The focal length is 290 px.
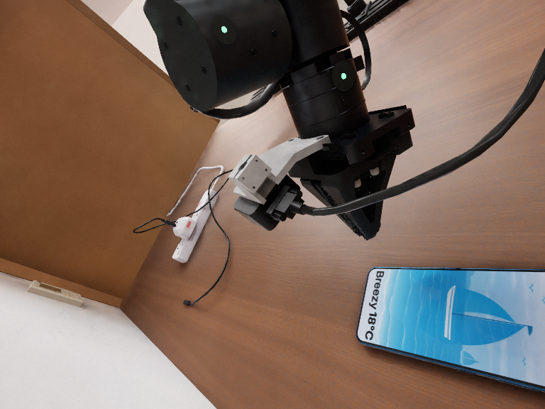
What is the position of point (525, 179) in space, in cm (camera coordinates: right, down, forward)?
(21.1, -2.1, 24.3)

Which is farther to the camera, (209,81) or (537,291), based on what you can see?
(537,291)

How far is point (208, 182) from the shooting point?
948 millimetres

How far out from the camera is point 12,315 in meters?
0.460

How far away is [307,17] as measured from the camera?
18.6 cm

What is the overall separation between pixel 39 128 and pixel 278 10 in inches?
42.26

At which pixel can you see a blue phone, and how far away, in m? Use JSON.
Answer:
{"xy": [399, 304], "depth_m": 0.261}

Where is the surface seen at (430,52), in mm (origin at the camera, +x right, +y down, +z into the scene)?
(228, -220, 421)

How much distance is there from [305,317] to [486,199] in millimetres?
224

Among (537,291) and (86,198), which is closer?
(537,291)

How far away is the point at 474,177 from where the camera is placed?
10.92 inches

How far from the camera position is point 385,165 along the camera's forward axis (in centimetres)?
23.7

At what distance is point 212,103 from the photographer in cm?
16.6

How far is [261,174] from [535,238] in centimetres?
21.1

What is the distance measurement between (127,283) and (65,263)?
20.2 centimetres

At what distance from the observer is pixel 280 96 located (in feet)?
2.730

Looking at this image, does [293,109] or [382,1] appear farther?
[382,1]

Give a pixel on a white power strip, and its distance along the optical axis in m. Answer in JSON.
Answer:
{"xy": [181, 255], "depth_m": 0.730}

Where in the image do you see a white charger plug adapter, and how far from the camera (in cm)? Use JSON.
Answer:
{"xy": [184, 224], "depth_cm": 72.8}

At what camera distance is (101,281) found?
0.987 m
